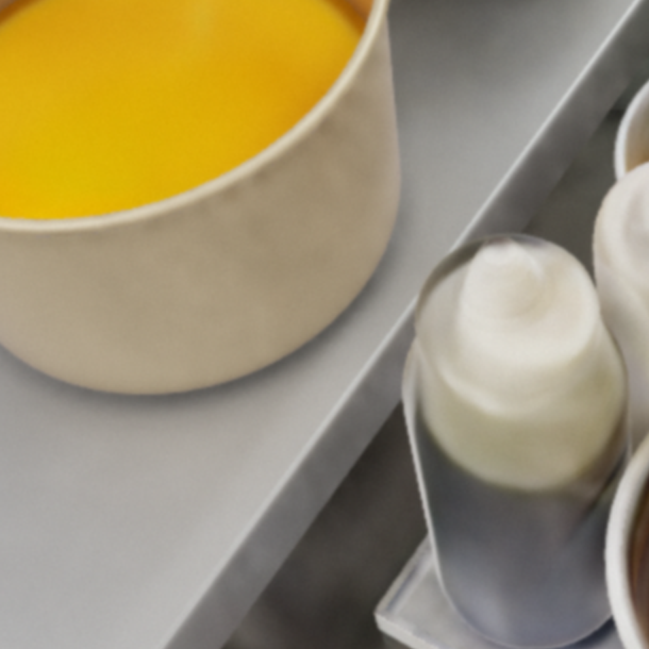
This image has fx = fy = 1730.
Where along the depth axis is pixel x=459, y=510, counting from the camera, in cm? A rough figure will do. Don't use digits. Fifty-seven centimetres.
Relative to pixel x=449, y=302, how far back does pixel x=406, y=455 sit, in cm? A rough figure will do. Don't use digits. Forty-five centimetres.
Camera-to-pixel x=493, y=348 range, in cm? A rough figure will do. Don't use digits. Fifty-one centimetres.
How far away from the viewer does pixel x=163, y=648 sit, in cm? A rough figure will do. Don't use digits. Fifty-nine centimetres.
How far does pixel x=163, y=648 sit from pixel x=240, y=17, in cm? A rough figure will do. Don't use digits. Twenty-four centimetres.
